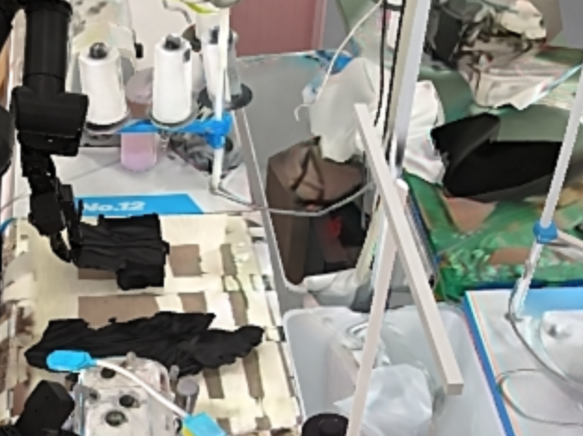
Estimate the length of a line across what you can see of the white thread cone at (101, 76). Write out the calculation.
True size ~ 16.6 cm
Endpoints: (97, 42), (107, 124)
Apparent size = sqrt((107 - 97)**2 + (124 - 42)**2) = 83 px
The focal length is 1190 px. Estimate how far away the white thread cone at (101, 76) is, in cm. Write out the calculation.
Depth = focal length * true size / apparent size = 1190 * 16.6 / 83 = 238.0 cm
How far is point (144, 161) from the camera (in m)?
2.562
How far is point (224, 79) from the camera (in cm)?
234.5
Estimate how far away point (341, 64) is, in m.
2.917
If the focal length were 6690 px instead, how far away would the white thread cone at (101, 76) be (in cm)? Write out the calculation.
Depth = focal length * true size / apparent size = 6690 * 16.6 / 83 = 1338.0 cm
